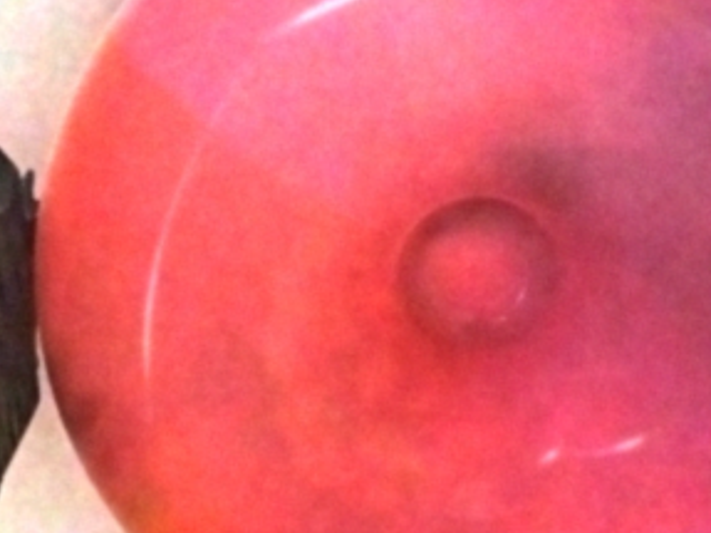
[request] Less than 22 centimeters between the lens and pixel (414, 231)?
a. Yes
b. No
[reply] a
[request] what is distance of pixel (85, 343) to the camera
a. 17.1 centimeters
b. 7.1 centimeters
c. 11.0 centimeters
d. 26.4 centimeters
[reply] c
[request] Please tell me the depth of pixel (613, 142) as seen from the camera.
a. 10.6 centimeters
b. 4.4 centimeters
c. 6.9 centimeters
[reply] a
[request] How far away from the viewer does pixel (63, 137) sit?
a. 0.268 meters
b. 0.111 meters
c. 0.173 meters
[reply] b
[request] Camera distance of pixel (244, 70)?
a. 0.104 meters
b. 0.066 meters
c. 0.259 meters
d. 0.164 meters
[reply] a
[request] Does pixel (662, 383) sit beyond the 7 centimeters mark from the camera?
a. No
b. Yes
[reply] b
